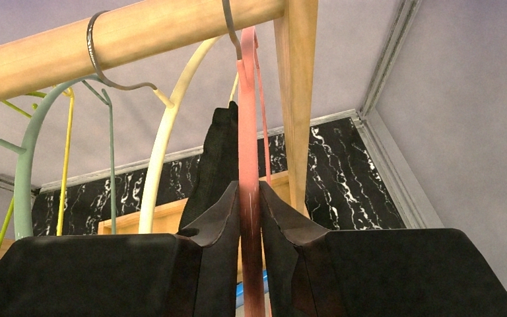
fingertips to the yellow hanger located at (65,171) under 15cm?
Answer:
No
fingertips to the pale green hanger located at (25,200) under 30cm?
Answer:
Yes
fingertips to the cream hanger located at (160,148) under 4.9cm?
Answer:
No
